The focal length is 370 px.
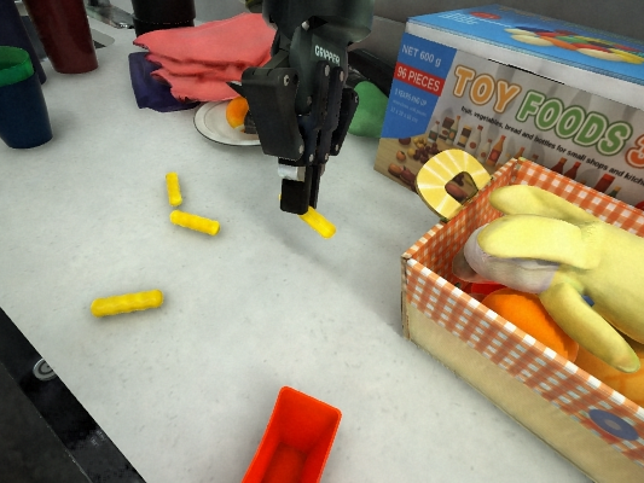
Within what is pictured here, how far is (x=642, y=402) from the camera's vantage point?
8.52 inches

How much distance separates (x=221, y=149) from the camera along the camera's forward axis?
48.9cm

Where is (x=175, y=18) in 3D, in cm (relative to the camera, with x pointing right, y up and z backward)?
(-26.8, 40.8, -67.7)

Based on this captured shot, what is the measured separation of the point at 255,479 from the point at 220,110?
0.48m

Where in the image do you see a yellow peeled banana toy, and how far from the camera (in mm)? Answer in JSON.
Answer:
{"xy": [590, 254], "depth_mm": 194}

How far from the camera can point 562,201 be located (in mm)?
228

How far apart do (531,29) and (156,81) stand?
0.51 meters

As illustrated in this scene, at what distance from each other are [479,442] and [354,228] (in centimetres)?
22.0

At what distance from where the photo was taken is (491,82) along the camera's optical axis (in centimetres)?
33.4

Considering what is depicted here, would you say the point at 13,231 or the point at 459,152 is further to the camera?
the point at 13,231

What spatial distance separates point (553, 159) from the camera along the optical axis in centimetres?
32.8

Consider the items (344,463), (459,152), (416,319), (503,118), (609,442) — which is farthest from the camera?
(503,118)

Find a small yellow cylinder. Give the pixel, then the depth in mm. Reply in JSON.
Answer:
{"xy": [308, 217], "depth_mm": 287}

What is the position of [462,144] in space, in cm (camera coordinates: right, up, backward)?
(14.1, 9.8, -38.0)

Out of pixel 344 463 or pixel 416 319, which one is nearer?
pixel 344 463

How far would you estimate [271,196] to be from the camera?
16.82 inches

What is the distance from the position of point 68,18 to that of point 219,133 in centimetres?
31.3

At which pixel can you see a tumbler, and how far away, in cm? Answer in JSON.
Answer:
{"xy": [77, 57], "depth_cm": 59.6}

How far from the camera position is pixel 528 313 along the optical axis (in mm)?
218

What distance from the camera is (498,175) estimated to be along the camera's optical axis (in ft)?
1.02
